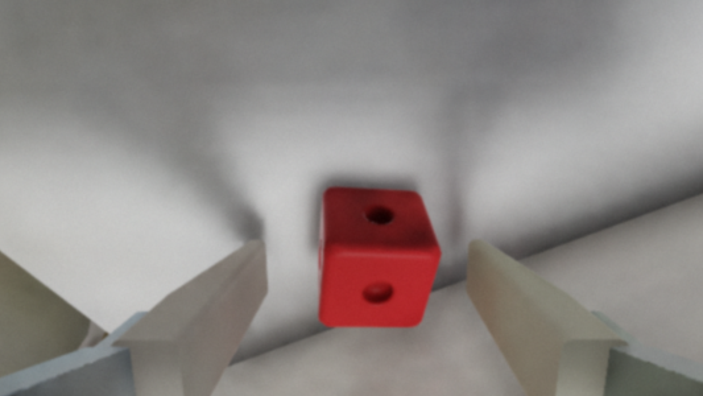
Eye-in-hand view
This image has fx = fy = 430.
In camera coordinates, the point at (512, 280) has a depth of 9.9 cm.
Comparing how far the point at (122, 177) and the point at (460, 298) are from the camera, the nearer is the point at (122, 177).
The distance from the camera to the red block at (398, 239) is 11.9 cm.
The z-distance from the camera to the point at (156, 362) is 7.3 cm.
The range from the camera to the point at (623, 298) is 13.5 cm.
